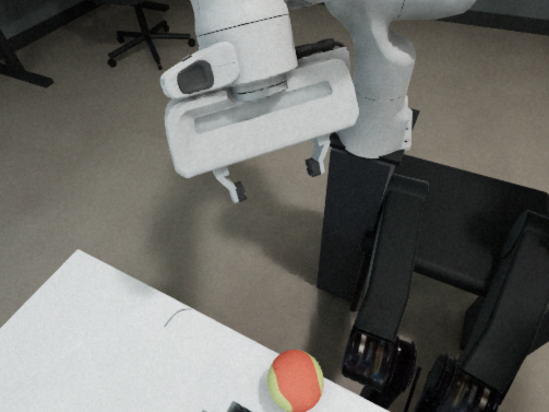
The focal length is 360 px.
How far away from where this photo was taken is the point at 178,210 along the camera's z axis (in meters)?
1.637

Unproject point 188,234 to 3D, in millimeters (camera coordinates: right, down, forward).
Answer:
(-373, 121, 1550)

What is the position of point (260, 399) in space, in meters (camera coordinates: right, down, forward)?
(-0.018, 0.239, 0.457)

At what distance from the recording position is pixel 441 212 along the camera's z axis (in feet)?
3.339

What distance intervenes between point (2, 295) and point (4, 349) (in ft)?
3.724

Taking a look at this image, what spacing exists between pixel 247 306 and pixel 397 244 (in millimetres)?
696

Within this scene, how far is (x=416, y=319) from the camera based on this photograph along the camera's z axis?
50.55 inches

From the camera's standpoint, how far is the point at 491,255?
0.928 metres

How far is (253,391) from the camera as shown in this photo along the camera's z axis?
1.517 feet

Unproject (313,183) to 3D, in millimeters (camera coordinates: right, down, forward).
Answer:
(186, -110, 1712)

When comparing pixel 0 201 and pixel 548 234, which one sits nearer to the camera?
pixel 548 234

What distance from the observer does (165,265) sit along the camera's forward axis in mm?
1458

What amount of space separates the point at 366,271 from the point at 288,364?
28.07 inches

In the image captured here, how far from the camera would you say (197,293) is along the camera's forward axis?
4.511 feet

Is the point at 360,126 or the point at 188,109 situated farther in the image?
the point at 360,126

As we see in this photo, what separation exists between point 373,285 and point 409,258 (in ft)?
0.346

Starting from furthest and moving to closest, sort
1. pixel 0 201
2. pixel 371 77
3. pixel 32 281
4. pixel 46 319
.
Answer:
pixel 0 201, pixel 32 281, pixel 371 77, pixel 46 319

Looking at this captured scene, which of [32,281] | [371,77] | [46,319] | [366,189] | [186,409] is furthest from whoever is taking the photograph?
[32,281]

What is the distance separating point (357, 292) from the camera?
1.193 meters

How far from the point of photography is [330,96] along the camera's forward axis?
14.27 inches

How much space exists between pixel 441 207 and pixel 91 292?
90.1 centimetres

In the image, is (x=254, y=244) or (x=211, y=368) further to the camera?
(x=254, y=244)

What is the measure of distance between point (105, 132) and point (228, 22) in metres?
1.991
